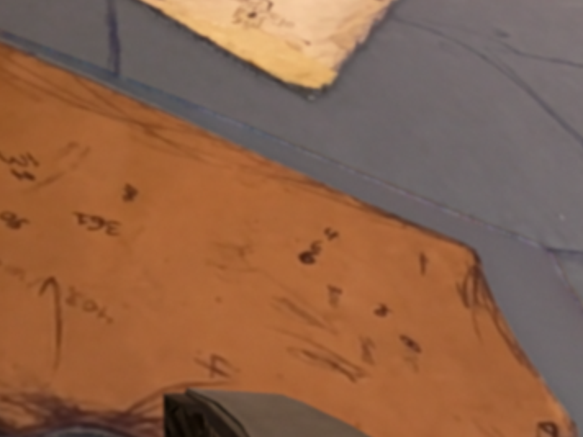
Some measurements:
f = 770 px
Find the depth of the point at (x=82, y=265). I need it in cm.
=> 24.9 centimeters.
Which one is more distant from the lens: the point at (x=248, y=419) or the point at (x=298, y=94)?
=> The point at (x=298, y=94).
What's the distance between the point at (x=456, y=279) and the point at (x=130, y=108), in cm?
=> 15.0 centimeters.
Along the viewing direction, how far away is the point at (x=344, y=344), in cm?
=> 26.6 centimeters.
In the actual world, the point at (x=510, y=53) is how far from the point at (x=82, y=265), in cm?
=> 38.1 centimeters.
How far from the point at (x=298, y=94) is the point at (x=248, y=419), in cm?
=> 32.9 centimeters.
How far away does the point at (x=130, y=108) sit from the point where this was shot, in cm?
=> 32.3 centimeters.
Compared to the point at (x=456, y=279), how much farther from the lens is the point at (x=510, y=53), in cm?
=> 22.0 centimeters.
